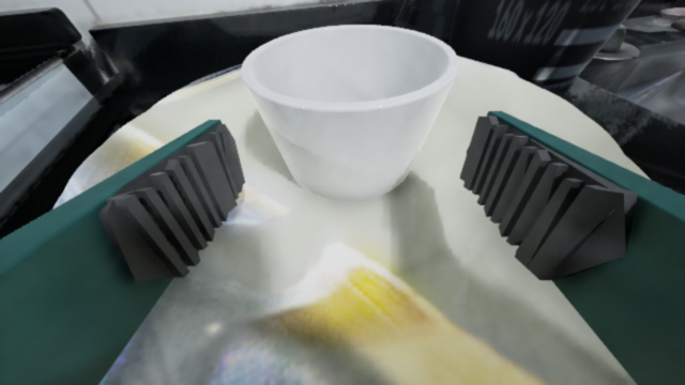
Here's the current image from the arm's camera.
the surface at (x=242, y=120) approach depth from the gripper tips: 7.1 centimetres.
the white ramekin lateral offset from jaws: 0.7 centimetres to the right.
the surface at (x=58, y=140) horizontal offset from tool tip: 24.5 centimetres to the left.
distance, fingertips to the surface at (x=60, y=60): 33.0 centimetres.
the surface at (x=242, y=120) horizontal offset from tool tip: 6.9 centimetres to the left.
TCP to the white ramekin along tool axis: 6.7 centimetres.
